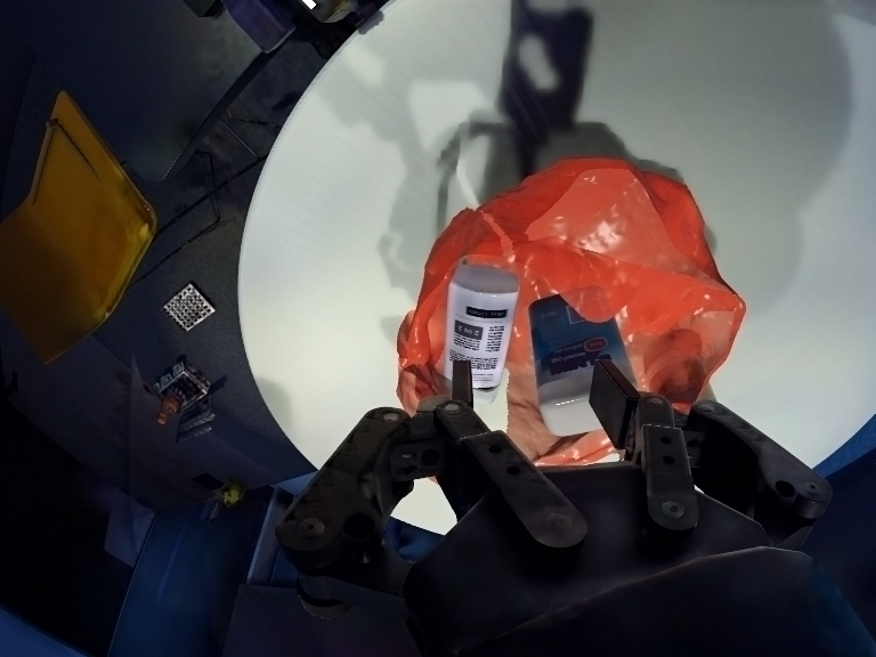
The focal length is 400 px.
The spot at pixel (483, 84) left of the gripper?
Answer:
Yes
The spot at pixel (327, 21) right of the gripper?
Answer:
No
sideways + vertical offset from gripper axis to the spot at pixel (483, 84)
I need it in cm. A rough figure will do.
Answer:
2 left, 14 up
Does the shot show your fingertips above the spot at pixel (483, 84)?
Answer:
No
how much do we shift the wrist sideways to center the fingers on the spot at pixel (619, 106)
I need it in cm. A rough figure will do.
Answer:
6 right
